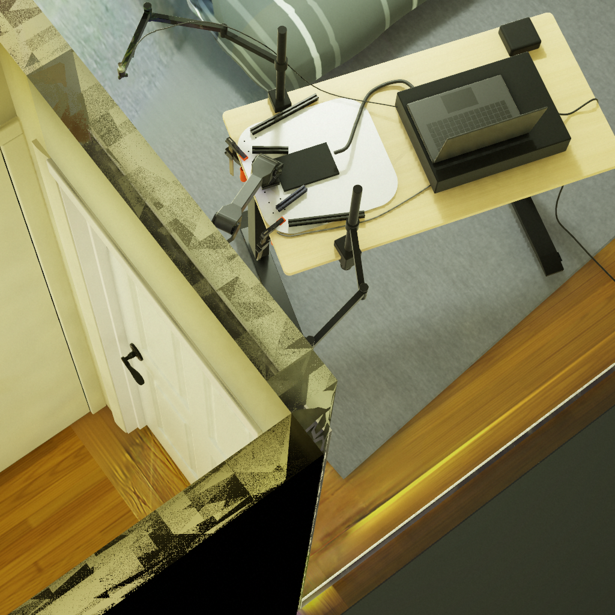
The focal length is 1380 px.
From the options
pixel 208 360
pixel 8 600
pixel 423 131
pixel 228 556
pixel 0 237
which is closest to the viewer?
pixel 228 556

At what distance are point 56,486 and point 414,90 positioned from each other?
1.923 metres

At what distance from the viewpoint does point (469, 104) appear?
454.9 centimetres

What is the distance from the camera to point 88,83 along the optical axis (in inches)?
116.34

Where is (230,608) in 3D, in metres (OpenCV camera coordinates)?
(-0.184, 0.717, 3.278)

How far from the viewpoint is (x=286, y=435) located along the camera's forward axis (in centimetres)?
271.6

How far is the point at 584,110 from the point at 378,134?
0.711 meters

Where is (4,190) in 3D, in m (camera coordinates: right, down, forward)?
(-0.759, -0.294, 3.454)

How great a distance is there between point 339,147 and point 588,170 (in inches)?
32.83

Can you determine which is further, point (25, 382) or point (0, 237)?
point (25, 382)

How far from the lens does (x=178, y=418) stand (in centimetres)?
437.8

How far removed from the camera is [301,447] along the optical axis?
270.7cm

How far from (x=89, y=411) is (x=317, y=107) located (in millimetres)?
1436

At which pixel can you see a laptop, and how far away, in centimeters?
(471, 107), 454.6 centimeters

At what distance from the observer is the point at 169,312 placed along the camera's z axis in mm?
3038

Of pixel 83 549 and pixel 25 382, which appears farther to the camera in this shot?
pixel 83 549

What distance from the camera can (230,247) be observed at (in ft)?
8.970

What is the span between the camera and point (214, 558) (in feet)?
8.846
